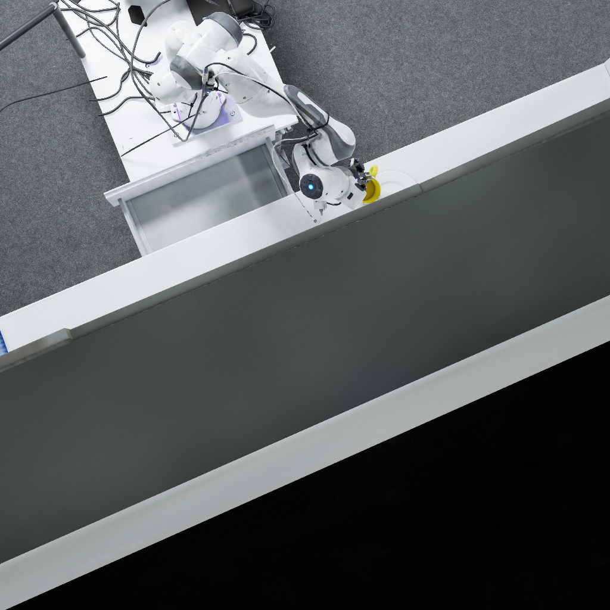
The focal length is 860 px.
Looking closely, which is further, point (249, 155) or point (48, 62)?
point (48, 62)

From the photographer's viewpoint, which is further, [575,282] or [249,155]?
[249,155]

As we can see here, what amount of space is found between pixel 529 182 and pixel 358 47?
2.514m

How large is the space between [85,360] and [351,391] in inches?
16.02

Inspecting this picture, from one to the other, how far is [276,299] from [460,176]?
35.1cm

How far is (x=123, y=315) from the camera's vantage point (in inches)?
51.71

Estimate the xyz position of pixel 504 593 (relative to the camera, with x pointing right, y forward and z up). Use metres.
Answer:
(0.828, 3.549, -1.194)

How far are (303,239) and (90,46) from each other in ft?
6.078

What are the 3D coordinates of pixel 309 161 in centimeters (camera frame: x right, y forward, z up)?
(1.2, 230.2, 38.5)

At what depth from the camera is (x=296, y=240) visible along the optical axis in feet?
4.381

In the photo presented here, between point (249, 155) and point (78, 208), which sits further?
point (78, 208)

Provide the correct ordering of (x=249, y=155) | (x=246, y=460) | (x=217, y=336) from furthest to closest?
1. (x=249, y=155)
2. (x=217, y=336)
3. (x=246, y=460)

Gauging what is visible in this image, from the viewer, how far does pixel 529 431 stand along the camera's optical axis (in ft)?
11.813

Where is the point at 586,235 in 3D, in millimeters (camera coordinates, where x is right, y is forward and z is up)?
(442, 1344, 110)

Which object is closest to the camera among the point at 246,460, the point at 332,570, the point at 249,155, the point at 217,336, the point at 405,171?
the point at 246,460

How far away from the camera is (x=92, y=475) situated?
1284mm

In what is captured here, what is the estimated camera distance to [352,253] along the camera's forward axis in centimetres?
132.6

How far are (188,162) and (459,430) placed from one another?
1.639 metres

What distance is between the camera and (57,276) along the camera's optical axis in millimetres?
3557

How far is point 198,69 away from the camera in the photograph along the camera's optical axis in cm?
215.5

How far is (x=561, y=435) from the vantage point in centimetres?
360.6

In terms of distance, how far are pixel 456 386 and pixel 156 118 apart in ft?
6.859

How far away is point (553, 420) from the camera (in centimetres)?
360.8
